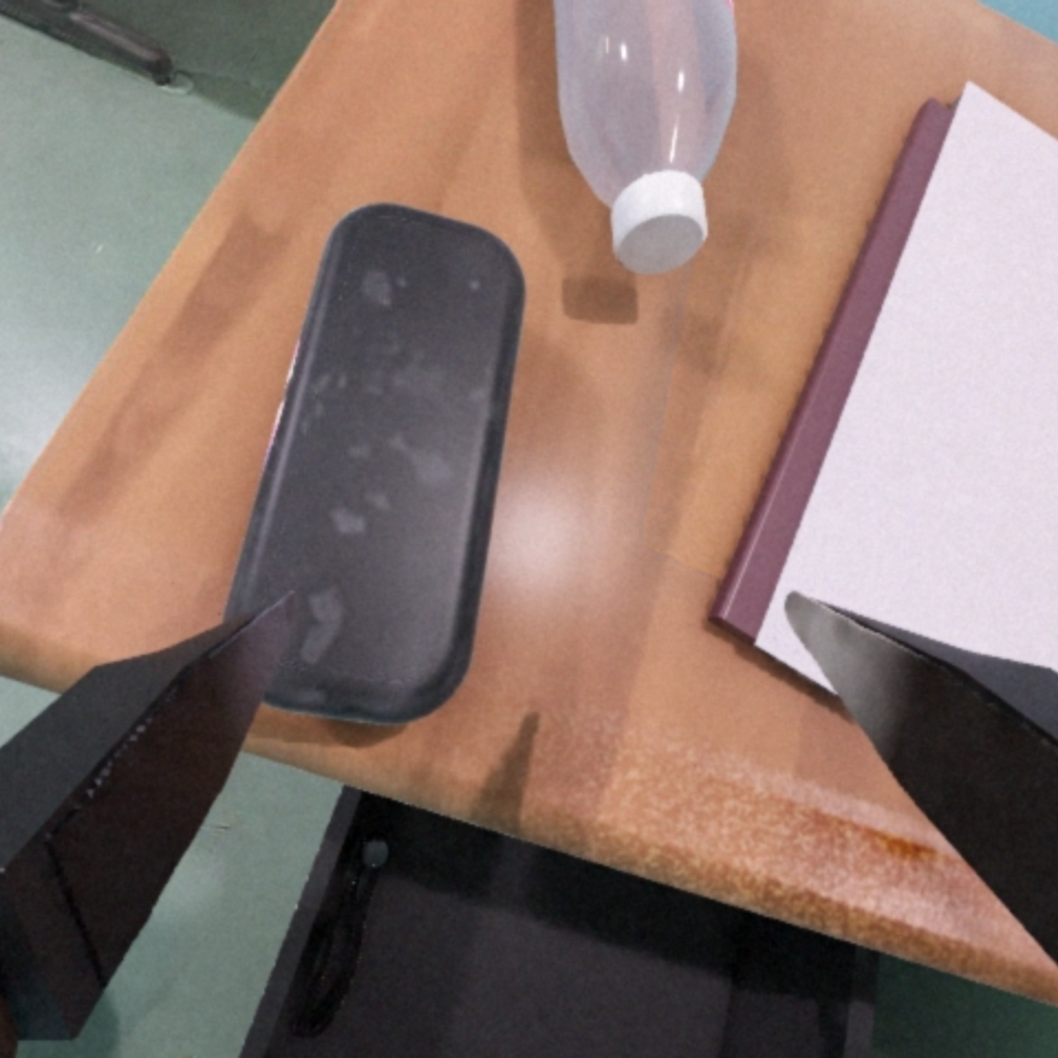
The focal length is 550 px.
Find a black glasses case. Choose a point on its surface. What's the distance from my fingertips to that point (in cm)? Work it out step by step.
Where the fingertips would meet: pixel (540, 591), depth ≈ 10.5 cm
Black glasses case: pixel (430, 344), depth ≈ 15.5 cm
Ahead = object depth − fingertip depth = 15.5 − 10.5 = 5.0 cm
Right of the fingertips ≈ -2.6 cm
Down from the fingertips ≈ -6.3 cm
Total distance = √(ahead² + right² + down²) = √(5.0² + (-2.6)² + (-6.3)²) = 8.5 cm
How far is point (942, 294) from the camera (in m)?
0.239
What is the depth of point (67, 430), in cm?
16.5
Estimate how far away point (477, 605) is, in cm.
14.4
